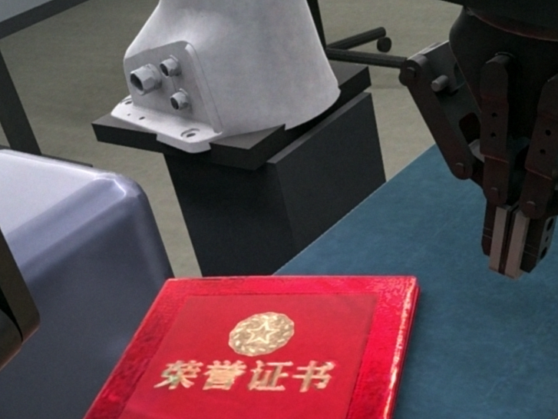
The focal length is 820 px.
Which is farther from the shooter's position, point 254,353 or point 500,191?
point 254,353

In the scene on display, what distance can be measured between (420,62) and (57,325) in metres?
0.35

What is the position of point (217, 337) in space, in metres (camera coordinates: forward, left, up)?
(0.448, 0.034, -0.070)

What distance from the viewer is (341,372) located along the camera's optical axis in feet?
1.32

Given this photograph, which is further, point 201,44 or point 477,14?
point 201,44

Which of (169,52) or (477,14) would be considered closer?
(477,14)

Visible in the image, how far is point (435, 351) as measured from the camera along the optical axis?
1.377 ft

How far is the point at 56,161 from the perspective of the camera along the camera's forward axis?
2.245 feet

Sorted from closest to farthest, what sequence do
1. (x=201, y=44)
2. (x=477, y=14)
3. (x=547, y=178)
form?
(x=477, y=14) → (x=547, y=178) → (x=201, y=44)

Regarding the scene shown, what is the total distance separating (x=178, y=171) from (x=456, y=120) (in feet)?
1.41

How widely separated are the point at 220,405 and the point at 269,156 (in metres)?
0.30

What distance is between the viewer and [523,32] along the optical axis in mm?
288

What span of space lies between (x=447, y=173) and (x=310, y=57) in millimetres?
173

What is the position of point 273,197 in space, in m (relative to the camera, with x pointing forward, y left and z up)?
(0.683, 0.004, 0.010)

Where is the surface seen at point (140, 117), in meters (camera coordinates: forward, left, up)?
(0.754, 0.127, 0.084)

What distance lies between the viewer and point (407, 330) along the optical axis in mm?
422

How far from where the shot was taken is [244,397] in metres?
0.40

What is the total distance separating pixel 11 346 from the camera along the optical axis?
0.435 feet

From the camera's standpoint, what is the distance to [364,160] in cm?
75.4

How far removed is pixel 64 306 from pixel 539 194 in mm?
369

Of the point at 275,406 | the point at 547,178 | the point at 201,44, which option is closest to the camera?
the point at 547,178

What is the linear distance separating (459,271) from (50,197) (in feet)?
1.03

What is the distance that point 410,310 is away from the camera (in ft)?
1.43
